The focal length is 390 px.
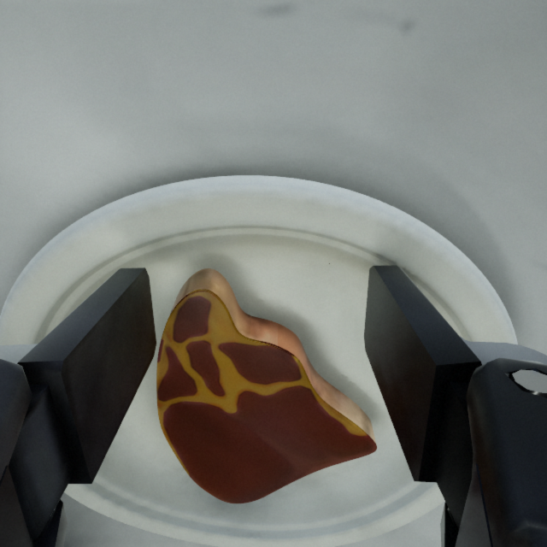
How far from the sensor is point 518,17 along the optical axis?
7.6 centimetres

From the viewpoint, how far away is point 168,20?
78 millimetres

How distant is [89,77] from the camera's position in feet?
0.274

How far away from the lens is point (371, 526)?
14.2 centimetres

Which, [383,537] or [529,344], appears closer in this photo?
[529,344]

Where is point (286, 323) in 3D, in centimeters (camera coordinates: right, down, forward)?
(0.4, 1.5, 11.4)

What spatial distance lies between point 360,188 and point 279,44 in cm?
3.6

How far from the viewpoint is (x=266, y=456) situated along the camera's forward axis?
12.9 centimetres

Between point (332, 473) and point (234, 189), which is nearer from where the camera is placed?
point (234, 189)

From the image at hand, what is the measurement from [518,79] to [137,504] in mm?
174

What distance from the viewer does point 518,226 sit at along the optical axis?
0.099 metres

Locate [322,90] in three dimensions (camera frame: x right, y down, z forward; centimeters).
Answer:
(1.1, -4.0, 8.4)

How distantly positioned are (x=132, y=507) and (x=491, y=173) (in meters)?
0.159

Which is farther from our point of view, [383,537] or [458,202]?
[383,537]

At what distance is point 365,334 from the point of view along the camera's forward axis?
90 mm

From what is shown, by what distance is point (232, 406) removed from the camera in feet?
0.381

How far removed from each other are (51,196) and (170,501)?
0.119m
